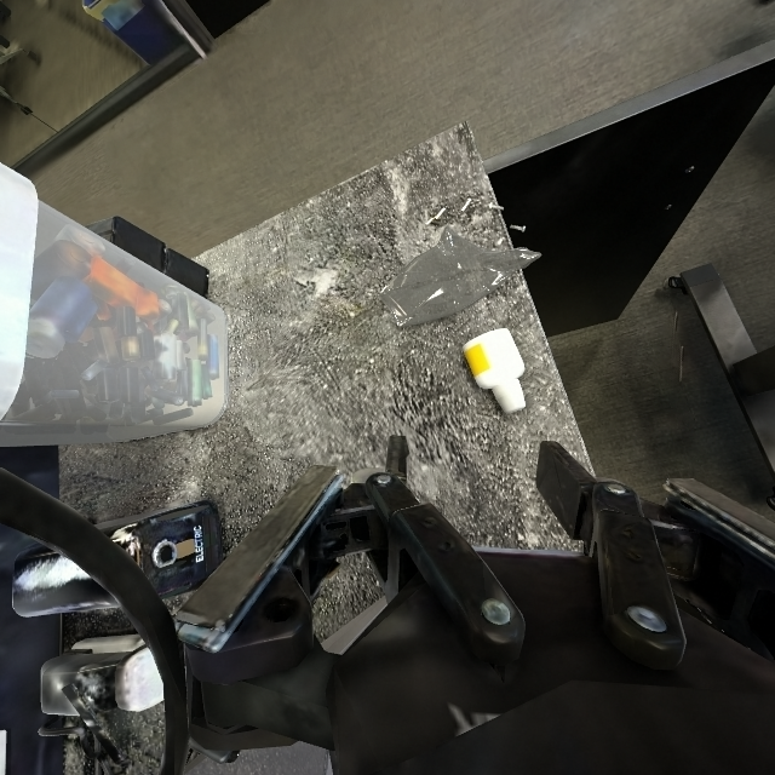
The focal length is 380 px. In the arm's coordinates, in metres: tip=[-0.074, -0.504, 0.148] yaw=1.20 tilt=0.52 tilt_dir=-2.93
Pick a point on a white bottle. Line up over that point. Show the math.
White bottle: at (492, 368)
Where the gripper would land: (497, 453)
Offset right in the image ≈ -0.002 m
Offset up in the image ≈ 0.069 m
Image right, in the arm's axes = (cos(yaw), sin(yaw)) = (cos(1.20), sin(1.20)) = (0.362, 0.932)
Image up, in the arm's axes = (-sin(yaw), cos(yaw)) = (-0.932, 0.362)
Move = offset right * image right + offset up * image up = -0.002 * (0.362, 0.932) + 0.069 * (-0.932, 0.362) = (-0.065, 0.023) m
New position = tip + move = (-0.074, -0.504) + (-0.065, 0.023) = (-0.139, -0.481) m
Distance to move = sqrt((-0.065)^2 + 0.023^2) = 0.069 m
Lined up before moving (within 0.02 m)? 0.069 >= 0.02, so no
